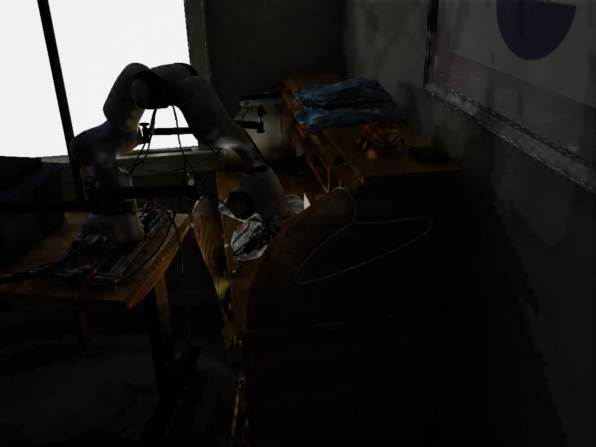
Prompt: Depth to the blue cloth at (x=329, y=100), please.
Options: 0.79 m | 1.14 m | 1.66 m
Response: 1.66 m

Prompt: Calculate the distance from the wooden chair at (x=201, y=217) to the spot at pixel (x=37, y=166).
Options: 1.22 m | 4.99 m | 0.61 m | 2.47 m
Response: 0.61 m

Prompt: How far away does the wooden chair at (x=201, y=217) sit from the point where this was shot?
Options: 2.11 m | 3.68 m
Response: 2.11 m

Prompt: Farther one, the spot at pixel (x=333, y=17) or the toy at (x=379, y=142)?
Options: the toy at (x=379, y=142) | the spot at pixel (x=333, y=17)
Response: the spot at pixel (x=333, y=17)

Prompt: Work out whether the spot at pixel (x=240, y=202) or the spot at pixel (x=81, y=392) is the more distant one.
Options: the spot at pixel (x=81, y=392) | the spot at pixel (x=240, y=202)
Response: the spot at pixel (x=81, y=392)

